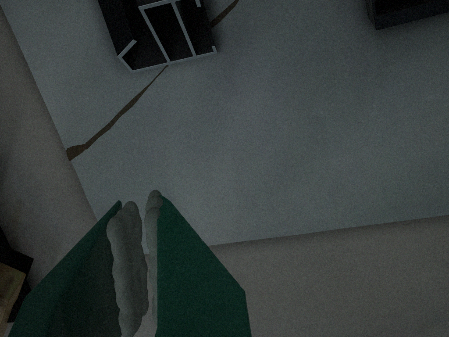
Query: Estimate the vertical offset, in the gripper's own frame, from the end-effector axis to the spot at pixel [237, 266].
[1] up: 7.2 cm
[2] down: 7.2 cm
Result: [2]
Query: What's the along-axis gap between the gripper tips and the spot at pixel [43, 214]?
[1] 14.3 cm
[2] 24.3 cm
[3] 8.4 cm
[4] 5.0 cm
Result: [3]
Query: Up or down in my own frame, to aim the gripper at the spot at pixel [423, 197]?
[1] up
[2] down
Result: [2]
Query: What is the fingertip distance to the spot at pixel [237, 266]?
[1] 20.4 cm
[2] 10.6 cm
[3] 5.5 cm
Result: [2]
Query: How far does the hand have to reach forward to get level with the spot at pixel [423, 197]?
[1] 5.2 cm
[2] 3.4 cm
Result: [1]
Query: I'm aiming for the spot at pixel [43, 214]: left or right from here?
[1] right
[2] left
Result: [2]
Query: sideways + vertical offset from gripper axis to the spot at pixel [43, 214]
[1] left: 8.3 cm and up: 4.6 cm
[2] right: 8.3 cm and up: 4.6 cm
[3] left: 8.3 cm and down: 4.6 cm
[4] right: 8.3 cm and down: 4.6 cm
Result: [3]
